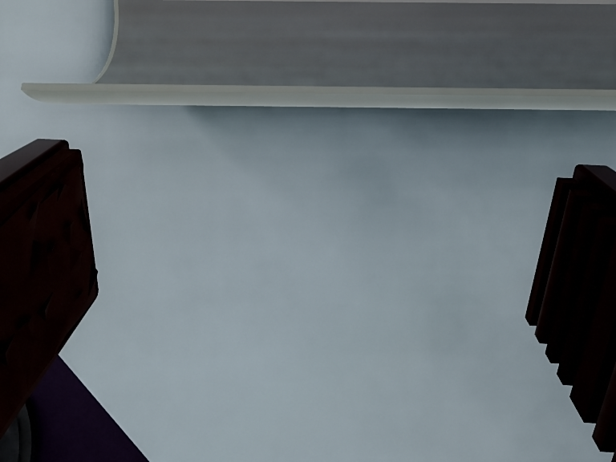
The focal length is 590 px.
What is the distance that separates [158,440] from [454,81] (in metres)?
0.12

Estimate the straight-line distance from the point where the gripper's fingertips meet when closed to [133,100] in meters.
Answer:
0.05

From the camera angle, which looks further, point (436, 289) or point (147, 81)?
point (436, 289)

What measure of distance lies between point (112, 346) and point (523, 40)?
0.429ft

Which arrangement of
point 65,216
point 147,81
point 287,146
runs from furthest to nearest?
1. point 287,146
2. point 147,81
3. point 65,216

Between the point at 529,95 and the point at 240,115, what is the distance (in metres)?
0.08

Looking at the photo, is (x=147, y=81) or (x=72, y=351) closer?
(x=147, y=81)

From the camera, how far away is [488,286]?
157 mm

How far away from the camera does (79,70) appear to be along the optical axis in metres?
0.15

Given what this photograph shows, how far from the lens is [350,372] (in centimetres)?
16.0

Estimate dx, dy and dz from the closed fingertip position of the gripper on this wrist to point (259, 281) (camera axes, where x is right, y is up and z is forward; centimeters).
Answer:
(-1.4, -1.3, 8.1)

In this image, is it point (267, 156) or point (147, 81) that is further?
point (267, 156)

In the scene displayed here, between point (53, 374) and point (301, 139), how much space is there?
0.55 m

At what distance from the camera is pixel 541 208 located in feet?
0.51

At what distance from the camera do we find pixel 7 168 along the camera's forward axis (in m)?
0.06

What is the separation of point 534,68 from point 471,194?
0.116 feet

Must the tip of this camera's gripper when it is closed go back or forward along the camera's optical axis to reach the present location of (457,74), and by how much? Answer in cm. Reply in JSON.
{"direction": "forward", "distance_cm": 5.5}

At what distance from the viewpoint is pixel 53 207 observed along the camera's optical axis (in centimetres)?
6.5

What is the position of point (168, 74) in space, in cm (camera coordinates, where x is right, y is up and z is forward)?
(-3.1, 3.5, 13.2)

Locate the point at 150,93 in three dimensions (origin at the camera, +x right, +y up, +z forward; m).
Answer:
(-0.026, 0.023, 0.098)

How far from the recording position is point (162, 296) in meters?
0.16

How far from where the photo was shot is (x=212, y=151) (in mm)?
155

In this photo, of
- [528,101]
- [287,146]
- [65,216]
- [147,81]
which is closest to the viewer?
[65,216]

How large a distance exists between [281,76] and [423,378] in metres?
0.09

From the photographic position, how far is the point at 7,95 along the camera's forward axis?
0.508ft

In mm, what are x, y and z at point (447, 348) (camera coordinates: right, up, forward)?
(38, -32, 159)

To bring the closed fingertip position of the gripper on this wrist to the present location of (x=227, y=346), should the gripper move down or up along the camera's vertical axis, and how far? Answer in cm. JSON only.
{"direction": "down", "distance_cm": 3.1}
